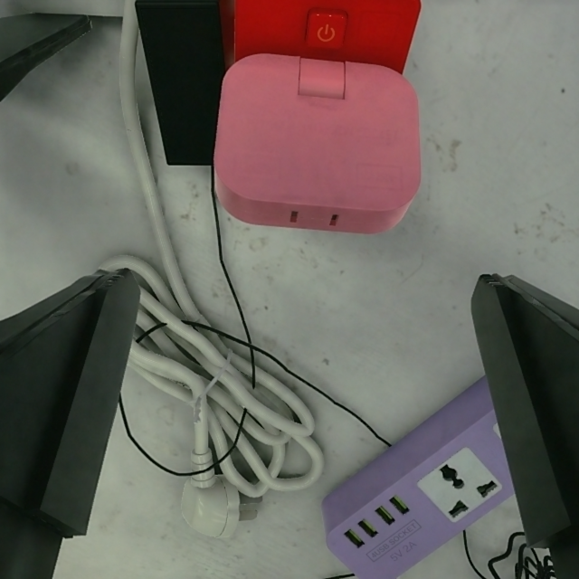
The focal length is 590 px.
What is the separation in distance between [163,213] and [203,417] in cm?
10.8

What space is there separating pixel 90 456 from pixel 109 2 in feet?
0.660

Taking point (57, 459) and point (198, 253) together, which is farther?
point (198, 253)

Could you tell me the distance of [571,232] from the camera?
30.9 centimetres

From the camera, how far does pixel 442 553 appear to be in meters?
0.366

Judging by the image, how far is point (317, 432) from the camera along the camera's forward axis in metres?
0.340

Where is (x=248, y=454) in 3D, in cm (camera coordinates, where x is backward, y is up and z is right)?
(-32.8, -9.2, -2.3)

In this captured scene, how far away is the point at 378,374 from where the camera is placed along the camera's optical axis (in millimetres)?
330

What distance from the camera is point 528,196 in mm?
303

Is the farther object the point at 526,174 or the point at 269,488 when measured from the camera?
the point at 269,488

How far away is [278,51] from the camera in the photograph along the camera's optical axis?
0.199 metres

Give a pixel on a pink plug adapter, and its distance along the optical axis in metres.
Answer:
(344, 118), 0.190 metres

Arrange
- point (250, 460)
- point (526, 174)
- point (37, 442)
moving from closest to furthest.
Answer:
point (37, 442), point (526, 174), point (250, 460)

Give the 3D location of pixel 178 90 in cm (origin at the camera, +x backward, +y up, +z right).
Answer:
(-23.0, 7.8, -4.3)

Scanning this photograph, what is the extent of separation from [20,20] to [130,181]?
8.4 centimetres

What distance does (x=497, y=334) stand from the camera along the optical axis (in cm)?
13.5

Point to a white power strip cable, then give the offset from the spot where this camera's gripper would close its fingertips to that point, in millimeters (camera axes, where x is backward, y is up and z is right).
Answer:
[155,213], offset (-151, 34, -71)

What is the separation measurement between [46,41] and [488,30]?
199 mm

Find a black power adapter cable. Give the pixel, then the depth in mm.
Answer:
(302,380), 320 mm

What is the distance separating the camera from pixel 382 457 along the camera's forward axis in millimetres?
338
